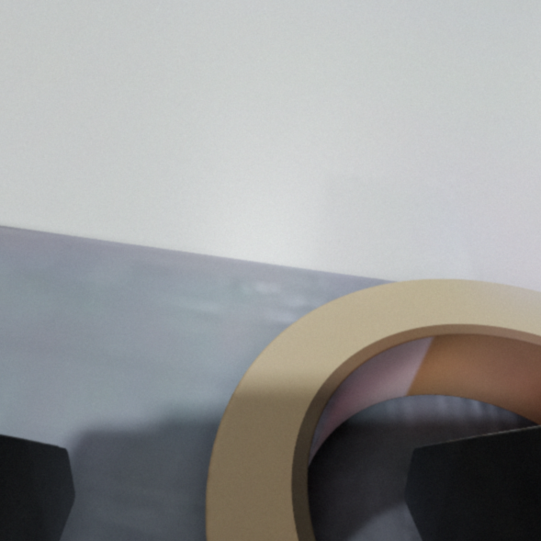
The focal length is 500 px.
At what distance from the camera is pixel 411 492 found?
3.40 inches

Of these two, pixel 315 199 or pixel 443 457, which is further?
pixel 315 199

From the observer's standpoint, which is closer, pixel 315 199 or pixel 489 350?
pixel 489 350

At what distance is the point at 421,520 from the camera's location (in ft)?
0.268

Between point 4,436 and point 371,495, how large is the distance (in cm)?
8.0

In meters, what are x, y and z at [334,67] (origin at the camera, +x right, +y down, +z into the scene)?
(0.031, -0.101, 0.274)

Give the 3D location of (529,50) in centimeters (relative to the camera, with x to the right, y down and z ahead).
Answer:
(13.6, -11.4, 29.5)

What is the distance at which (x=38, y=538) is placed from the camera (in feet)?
0.220

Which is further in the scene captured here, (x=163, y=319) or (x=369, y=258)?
(x=369, y=258)

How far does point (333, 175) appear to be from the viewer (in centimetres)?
20.1

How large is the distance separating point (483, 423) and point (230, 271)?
8.3 cm

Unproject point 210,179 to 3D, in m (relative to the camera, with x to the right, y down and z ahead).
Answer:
(-0.024, -0.034, 0.196)

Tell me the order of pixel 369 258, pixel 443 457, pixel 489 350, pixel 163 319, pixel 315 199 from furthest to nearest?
1. pixel 315 199
2. pixel 369 258
3. pixel 163 319
4. pixel 489 350
5. pixel 443 457

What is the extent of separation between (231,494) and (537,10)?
0.365 m

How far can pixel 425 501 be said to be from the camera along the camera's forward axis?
8.0cm

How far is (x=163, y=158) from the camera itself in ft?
0.676

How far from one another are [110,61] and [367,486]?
9.88 inches

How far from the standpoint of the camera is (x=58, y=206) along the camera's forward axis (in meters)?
0.180

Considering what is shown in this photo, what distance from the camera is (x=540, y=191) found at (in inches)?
7.80

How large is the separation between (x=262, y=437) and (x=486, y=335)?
0.183ft

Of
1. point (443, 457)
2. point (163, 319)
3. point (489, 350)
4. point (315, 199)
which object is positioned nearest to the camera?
point (443, 457)

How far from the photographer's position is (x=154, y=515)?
0.100 m

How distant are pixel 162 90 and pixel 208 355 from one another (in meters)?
0.164
